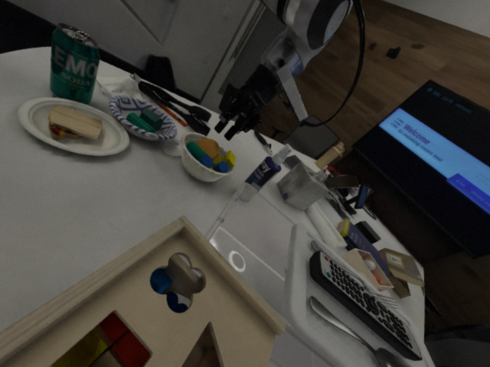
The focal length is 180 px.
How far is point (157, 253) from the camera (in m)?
0.148
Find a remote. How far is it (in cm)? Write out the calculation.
Position in the image: (399, 335)
Opposite edges: (309, 258), (421, 356)
Size in pixels = sqrt((421 - 309)^2 + (356 - 258)^2) = 149 px
Actual size: about 21.2 cm
Distance = focal length * actual size / size in pixels = 180 * 21.2 / 149 = 25.6 cm
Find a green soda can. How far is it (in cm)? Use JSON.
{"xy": [67, 70], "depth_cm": 32.2}
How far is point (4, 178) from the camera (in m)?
0.227
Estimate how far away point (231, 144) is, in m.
0.740
